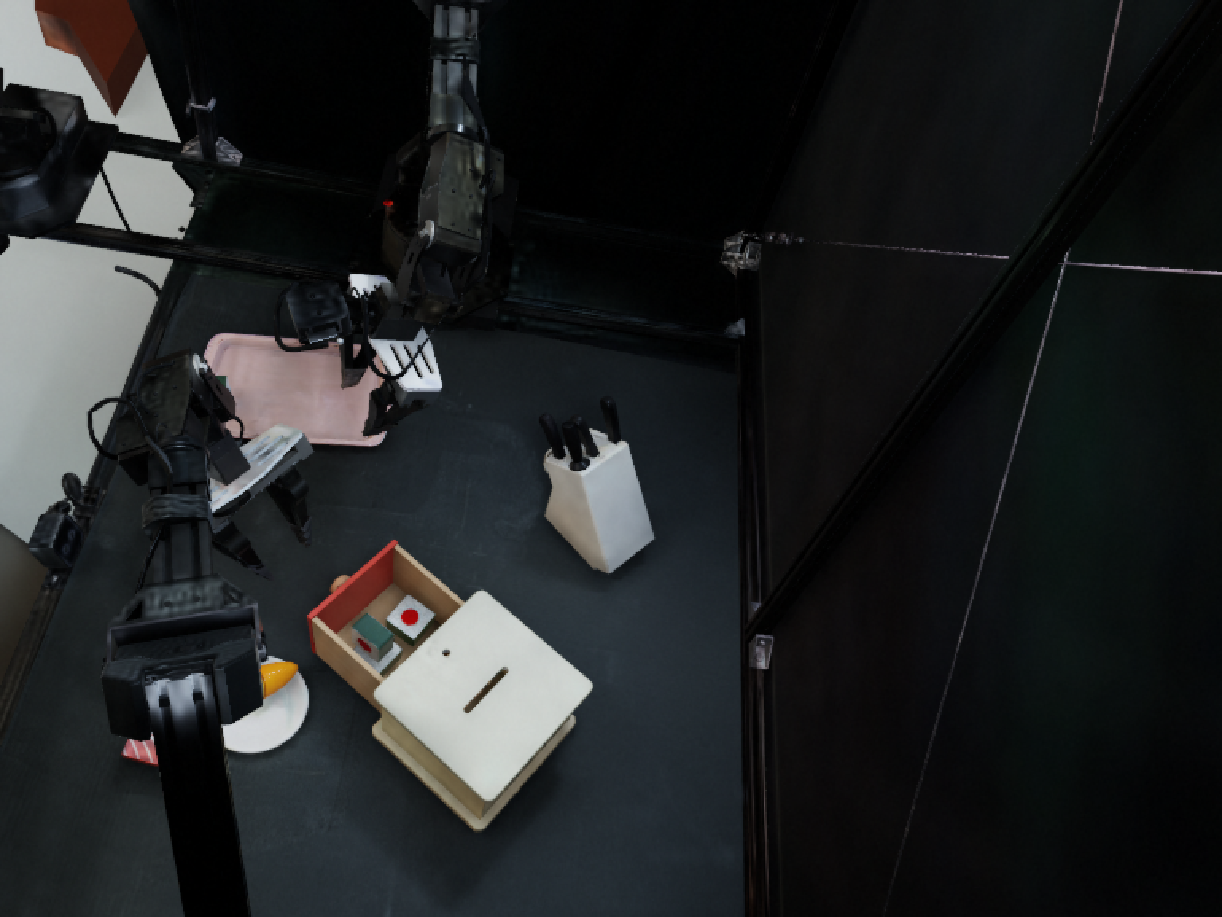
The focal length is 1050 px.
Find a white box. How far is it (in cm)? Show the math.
Position in the image: (500, 707)
Edge pixels: (333, 582), (541, 764)
Size in the image = √((541 − 333)² + (764 − 582)²) = 276 px
Actual size ≈ 27.8 cm
Depth = focal length × actual size ÷ size in the image = 1050 × 27.8 ÷ 276 = 105.8 cm
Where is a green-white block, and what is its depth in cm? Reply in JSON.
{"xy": [369, 631], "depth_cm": 103.6}
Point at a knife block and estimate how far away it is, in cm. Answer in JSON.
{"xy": [594, 499], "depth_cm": 113.0}
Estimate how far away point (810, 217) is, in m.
1.251
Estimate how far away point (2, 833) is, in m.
0.950
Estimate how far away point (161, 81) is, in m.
1.361
